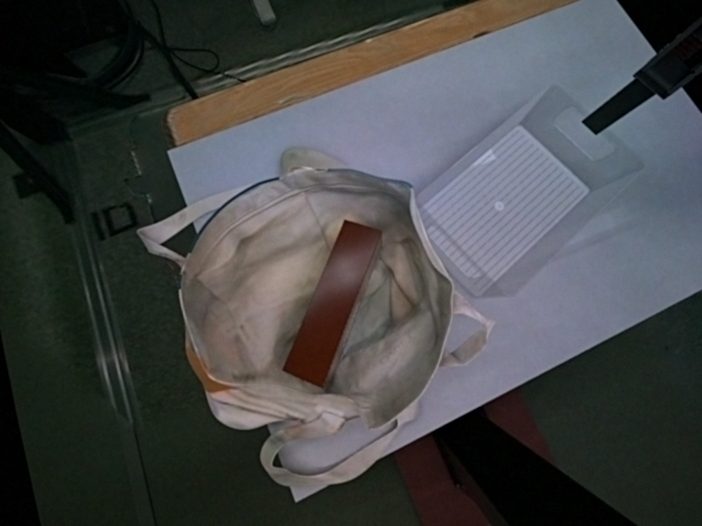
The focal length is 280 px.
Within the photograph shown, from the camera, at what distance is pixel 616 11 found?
480 mm

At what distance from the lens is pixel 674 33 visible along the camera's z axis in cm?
109.7

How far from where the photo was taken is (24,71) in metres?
0.906

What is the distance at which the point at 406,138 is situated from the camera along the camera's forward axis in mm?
423

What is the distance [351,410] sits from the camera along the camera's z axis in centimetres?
29.0

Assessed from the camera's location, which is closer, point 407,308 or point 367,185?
point 367,185

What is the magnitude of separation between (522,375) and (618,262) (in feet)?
0.712

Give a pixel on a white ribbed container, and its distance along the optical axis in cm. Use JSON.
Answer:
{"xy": [531, 164], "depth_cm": 41.4}

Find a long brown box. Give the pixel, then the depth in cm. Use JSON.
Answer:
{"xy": [319, 324], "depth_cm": 29.6}

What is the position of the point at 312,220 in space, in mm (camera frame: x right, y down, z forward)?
(-48, -53, 350)

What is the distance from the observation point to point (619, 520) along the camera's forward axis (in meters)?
0.427

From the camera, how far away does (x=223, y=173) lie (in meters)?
0.405

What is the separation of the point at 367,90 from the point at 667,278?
0.517 metres

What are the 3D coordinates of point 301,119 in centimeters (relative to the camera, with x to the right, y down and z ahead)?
(-7.6, -22.0, 42.4)

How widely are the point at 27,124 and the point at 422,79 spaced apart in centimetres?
142.8

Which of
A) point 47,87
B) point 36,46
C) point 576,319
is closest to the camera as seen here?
point 576,319

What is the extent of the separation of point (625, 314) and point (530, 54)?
1.413 ft

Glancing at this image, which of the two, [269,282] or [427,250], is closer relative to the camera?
[427,250]

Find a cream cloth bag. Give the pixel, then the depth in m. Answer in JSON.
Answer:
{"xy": [230, 311], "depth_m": 0.332}

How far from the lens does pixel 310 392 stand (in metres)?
0.299
